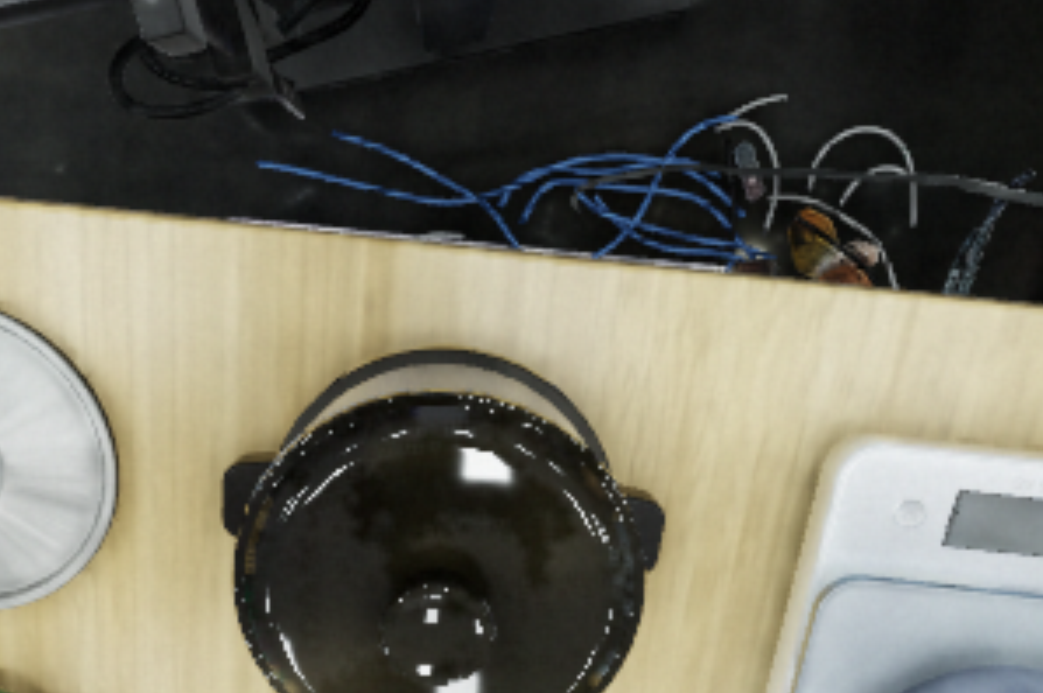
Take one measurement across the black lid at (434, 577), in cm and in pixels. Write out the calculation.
Actual span ~ 12.2 cm
Endpoints: (231, 577), (646, 577)
Apparent span = 646 - 231 = 415 px
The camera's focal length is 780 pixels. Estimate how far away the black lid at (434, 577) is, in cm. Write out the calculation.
Depth = focal length * actual span / apparent span = 780 * 12.2 / 415 = 22.9 cm
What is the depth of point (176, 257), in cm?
27.2
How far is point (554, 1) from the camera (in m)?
0.921
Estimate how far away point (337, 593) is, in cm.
22.2
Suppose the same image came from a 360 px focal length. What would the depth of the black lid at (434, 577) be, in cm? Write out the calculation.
Depth = focal length * actual span / apparent span = 360 * 12.2 / 415 = 10.6 cm
